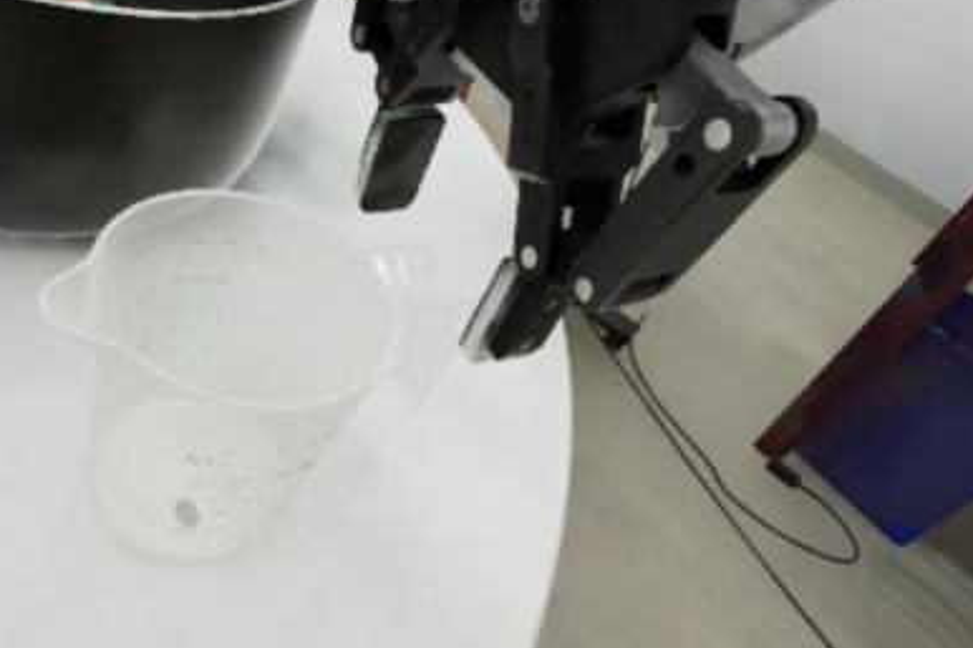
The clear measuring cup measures 10.1 centimeters across.
